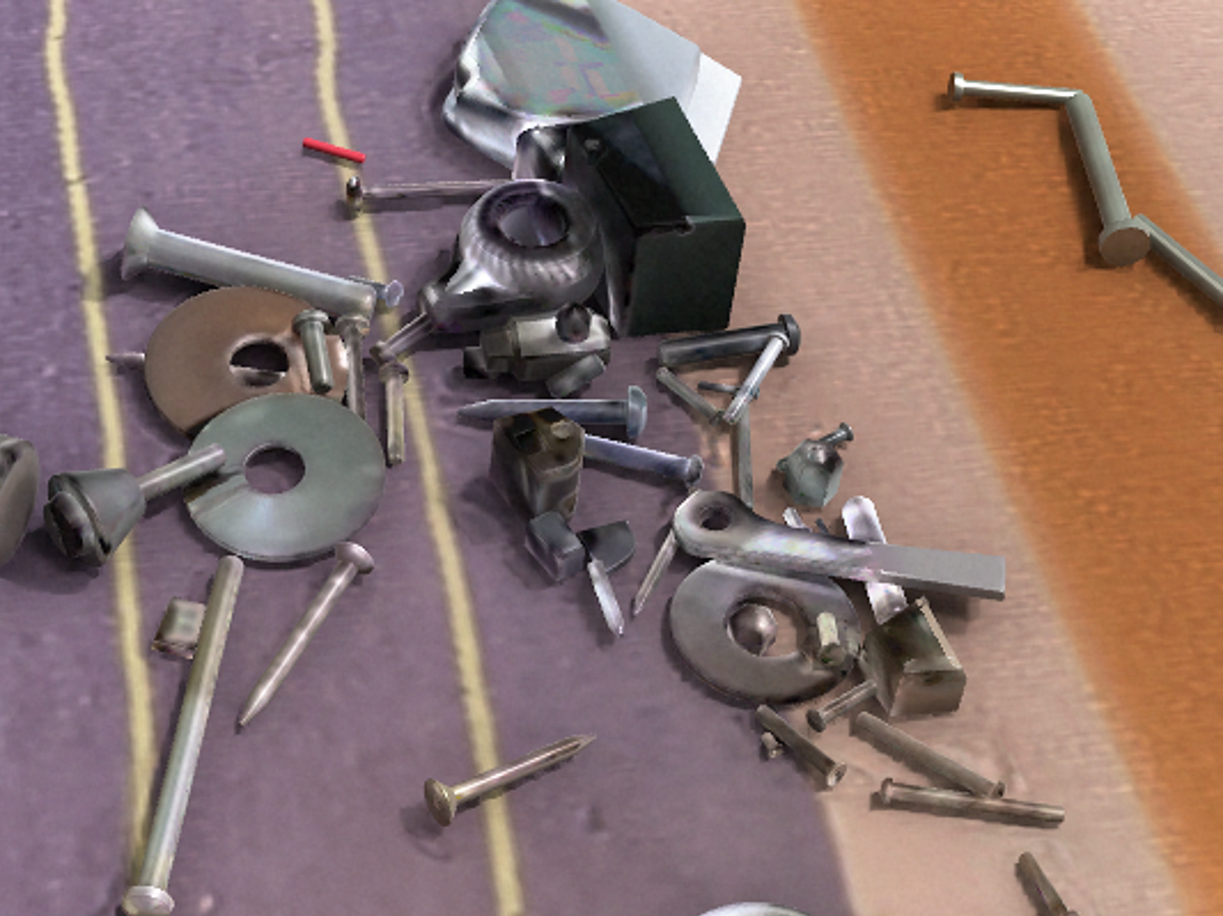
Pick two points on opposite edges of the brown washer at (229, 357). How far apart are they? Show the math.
True size ~ 2.9 cm
Endpoints: (145, 379), (337, 331)
Size in the image = sqrt((337 - 145)**2 + (379 - 331)**2) = 198 px
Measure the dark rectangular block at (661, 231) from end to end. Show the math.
True size ~ 3.5 cm
Endpoints: (628, 110), (689, 330)
Size in the image = sqrt((689 - 628)**2 + (330 - 110)**2) = 228 px
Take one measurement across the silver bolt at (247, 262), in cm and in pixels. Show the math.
True size ~ 3.7 cm
Endpoints: (126, 240), (368, 284)
Size in the image = sqrt((368 - 126)**2 + (284 - 240)**2) = 246 px
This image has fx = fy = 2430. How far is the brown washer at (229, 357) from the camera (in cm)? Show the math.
Distance from the camera = focal length * true size / size in the image = 2430 * 2.9 / 198 = 35.6 cm
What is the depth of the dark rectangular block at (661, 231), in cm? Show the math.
Distance from the camera = focal length * true size / size in the image = 2430 * 3.5 / 228 = 37.3 cm
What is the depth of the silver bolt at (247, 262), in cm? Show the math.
Distance from the camera = focal length * true size / size in the image = 2430 * 3.7 / 246 = 36.5 cm
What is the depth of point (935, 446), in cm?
35.7
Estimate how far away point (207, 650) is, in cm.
31.6
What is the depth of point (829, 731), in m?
0.318
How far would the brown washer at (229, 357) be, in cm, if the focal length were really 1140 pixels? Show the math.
Distance from the camera = focal length * true size / size in the image = 1140 * 2.9 / 198 = 16.7 cm
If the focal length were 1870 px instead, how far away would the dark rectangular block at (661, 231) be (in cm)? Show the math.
Distance from the camera = focal length * true size / size in the image = 1870 * 3.5 / 228 = 28.7 cm
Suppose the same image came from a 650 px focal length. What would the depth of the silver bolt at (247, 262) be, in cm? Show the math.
Distance from the camera = focal length * true size / size in the image = 650 * 3.7 / 246 = 9.8 cm
